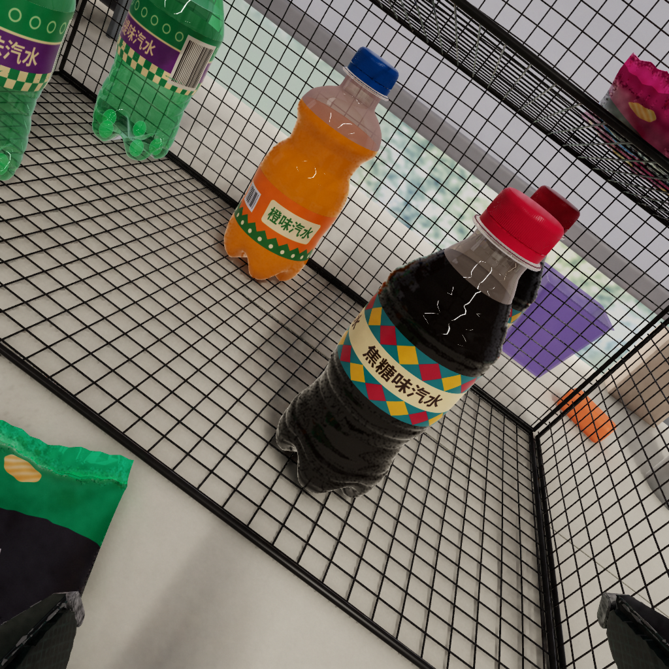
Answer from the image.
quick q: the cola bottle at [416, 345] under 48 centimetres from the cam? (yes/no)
yes

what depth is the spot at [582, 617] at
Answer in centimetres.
It's about 31.5 centimetres away.

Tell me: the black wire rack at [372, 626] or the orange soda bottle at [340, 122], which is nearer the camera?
The nearer one is the black wire rack.

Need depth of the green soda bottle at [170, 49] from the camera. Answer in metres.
It's roughly 0.366 metres from the lens.

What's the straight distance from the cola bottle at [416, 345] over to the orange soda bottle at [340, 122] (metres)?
Around 0.170 metres.

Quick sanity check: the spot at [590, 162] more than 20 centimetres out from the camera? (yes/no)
yes

